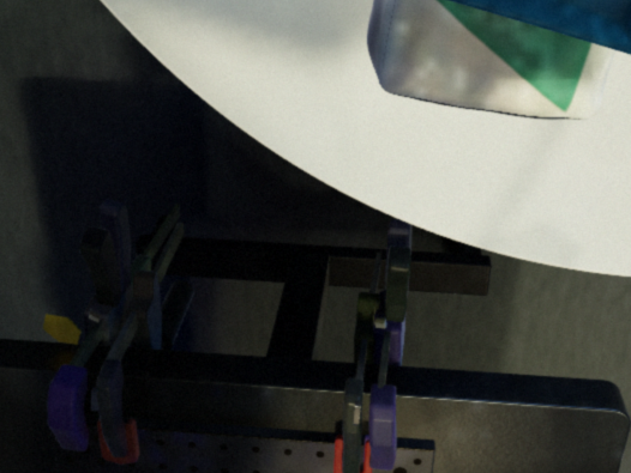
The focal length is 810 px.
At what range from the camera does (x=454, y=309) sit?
4.814ft

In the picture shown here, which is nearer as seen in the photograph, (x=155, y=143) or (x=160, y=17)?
(x=160, y=17)

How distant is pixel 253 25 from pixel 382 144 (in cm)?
11.3

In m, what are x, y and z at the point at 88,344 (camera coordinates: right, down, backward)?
(-0.175, 0.083, -0.624)

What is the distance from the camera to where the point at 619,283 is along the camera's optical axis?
4.614ft

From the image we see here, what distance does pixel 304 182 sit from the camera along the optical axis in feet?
4.514

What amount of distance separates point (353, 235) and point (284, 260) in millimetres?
163

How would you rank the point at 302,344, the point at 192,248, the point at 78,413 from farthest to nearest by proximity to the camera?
the point at 192,248 > the point at 302,344 > the point at 78,413

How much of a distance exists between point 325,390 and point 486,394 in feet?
0.403

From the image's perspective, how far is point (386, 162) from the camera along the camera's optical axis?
54.6 cm

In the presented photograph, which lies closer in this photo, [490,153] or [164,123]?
[490,153]

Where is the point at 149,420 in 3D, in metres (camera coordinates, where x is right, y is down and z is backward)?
(-0.132, 0.147, -0.641)

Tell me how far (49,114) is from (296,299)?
54.8 cm

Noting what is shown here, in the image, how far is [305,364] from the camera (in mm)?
641

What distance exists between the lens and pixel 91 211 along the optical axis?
4.742 ft

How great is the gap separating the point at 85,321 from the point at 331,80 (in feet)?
0.956

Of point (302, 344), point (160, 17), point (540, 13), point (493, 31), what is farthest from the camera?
point (302, 344)

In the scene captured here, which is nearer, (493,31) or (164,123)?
(493,31)

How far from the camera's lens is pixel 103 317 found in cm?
65.2

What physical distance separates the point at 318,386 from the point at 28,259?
1042 mm

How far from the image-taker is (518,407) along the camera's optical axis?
603 millimetres

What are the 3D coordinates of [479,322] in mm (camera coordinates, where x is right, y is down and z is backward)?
(302, 159, -1476)

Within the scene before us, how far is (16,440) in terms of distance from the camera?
0.669 m
